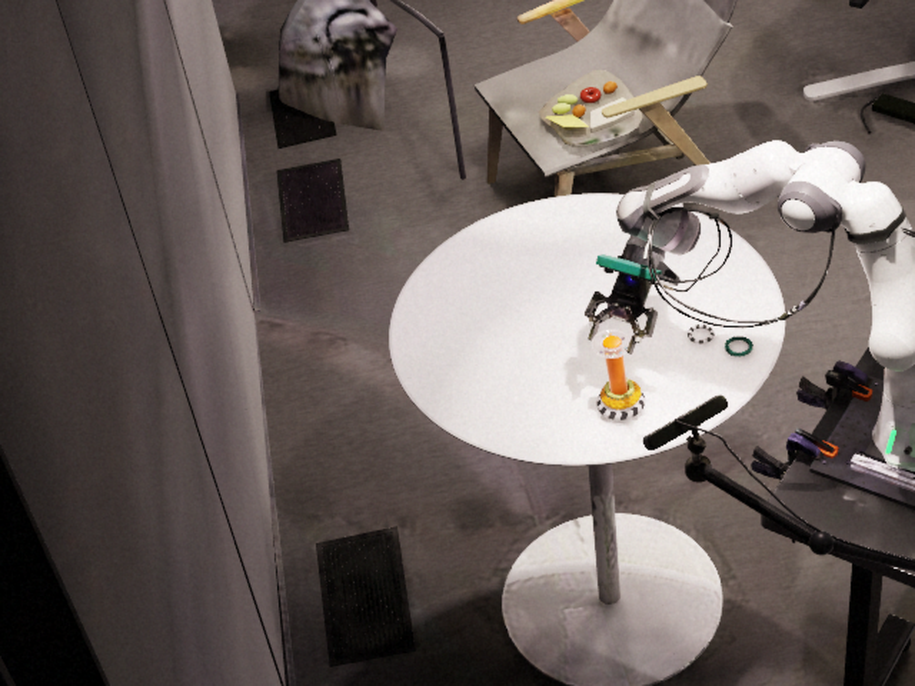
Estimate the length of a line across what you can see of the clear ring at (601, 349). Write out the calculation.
True span ≈ 7.7 cm
Edge pixels: (591, 343), (628, 343)
Span in the image = 628 − 591 = 37 px
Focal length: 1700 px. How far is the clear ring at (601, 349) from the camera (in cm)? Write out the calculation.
Depth = focal length × true span ÷ span in the image = 1700 × 7.7 ÷ 37 = 353.8 cm
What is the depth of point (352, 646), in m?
4.67
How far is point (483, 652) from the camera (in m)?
4.61
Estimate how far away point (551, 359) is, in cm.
386.1
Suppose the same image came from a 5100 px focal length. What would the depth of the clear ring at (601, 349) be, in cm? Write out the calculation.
Depth = focal length × true span ÷ span in the image = 5100 × 7.7 ÷ 37 = 1061.4 cm
